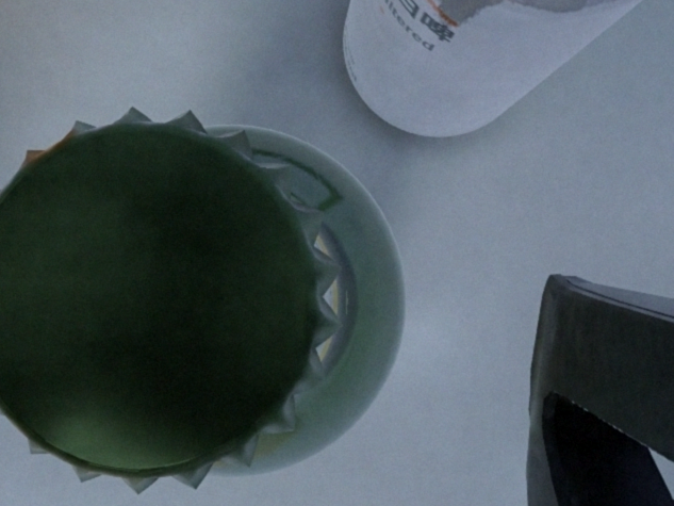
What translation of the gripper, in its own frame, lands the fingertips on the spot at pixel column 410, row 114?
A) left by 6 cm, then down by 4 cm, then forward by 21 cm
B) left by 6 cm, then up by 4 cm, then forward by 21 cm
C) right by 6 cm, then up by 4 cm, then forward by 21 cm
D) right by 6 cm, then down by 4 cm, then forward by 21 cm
D
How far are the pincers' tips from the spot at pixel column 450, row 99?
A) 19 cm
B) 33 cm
A
